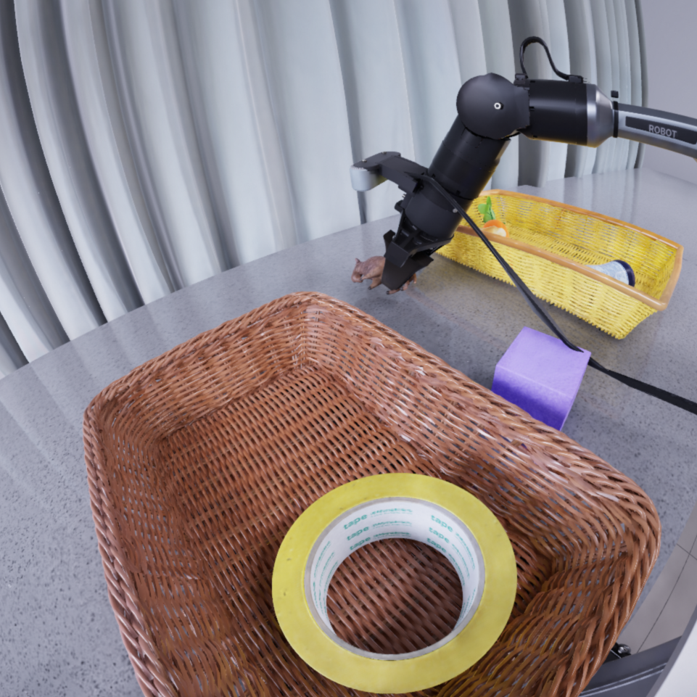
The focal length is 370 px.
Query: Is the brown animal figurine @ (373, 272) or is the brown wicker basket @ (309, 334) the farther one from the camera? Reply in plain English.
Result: The brown animal figurine, it's more distant.
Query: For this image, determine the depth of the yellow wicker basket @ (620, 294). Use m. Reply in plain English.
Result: Depth: 0.289 m.
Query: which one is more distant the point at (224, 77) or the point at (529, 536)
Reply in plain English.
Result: That's the point at (224, 77).
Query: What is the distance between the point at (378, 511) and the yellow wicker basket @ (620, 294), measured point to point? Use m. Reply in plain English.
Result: Estimated: 0.307 m.
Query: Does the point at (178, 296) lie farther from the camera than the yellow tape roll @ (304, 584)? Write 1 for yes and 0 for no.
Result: 1
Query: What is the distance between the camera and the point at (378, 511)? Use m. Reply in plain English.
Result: Approximately 0.173 m.
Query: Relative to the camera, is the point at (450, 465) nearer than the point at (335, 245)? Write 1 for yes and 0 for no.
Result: 1
